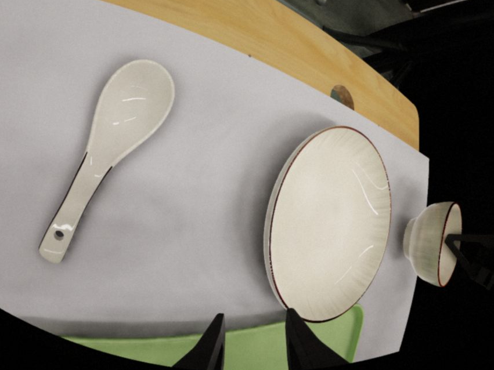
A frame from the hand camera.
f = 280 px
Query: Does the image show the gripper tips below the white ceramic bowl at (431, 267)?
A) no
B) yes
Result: B
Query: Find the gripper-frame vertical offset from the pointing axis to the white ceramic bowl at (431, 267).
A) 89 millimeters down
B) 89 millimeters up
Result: A
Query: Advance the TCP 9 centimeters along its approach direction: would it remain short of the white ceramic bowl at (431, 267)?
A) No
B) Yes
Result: B
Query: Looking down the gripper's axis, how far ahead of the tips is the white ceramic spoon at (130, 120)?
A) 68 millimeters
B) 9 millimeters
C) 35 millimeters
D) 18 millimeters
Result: A
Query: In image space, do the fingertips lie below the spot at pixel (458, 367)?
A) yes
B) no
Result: B
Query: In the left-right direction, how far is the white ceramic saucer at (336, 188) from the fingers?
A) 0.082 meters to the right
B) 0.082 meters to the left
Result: A
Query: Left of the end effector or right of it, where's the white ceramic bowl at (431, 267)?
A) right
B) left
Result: A
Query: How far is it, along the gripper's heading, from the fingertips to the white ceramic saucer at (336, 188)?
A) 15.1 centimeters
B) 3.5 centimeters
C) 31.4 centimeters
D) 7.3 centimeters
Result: A
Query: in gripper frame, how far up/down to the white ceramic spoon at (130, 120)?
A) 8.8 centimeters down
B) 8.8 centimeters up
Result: B
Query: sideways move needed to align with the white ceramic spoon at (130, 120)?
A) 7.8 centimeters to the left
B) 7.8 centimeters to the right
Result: A
